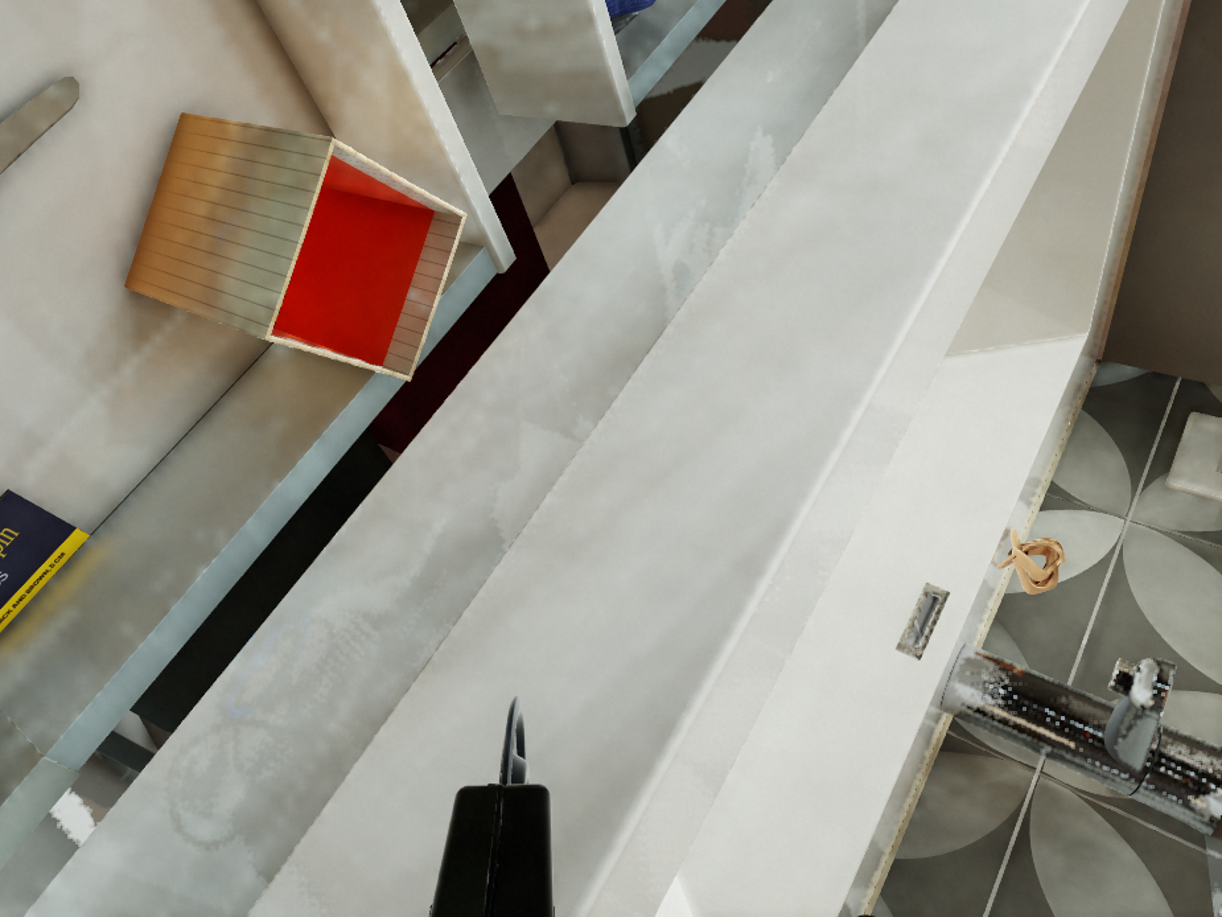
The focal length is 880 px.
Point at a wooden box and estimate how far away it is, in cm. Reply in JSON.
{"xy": [268, 259], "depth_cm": 28.9}
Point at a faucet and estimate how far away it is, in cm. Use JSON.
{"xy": [1073, 723], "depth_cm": 54.5}
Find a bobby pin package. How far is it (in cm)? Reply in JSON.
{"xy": [4, 537], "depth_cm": 32.1}
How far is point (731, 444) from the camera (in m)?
0.244
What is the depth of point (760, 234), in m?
0.295
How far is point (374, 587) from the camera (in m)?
0.284
